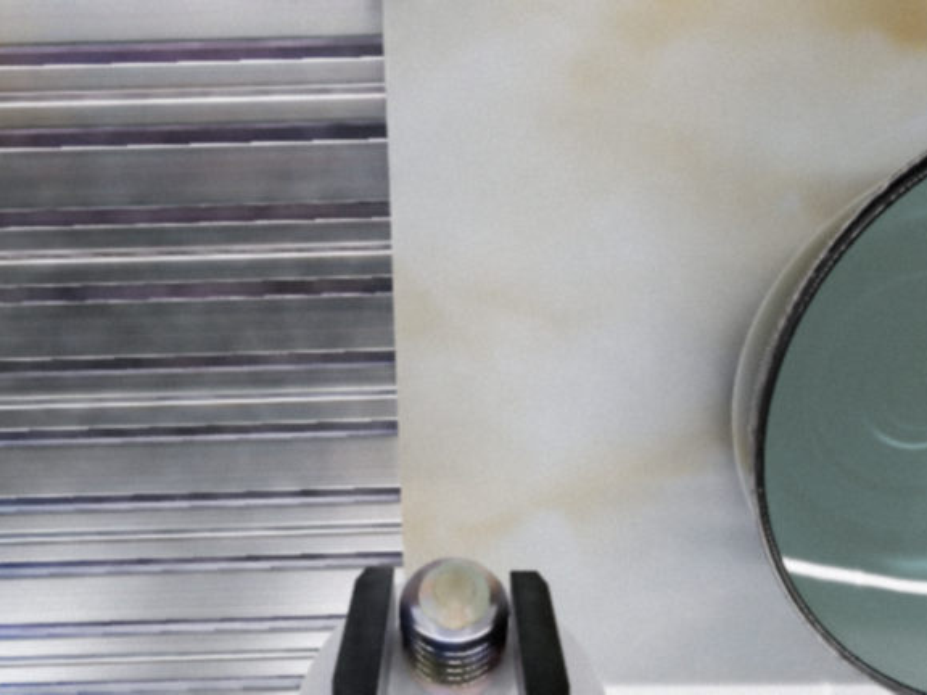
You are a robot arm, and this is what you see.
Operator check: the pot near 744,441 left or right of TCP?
right
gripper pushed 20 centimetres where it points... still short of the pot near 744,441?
no
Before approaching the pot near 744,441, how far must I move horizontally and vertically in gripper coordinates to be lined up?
13.5 centimetres to the right, 1.4 centimetres down
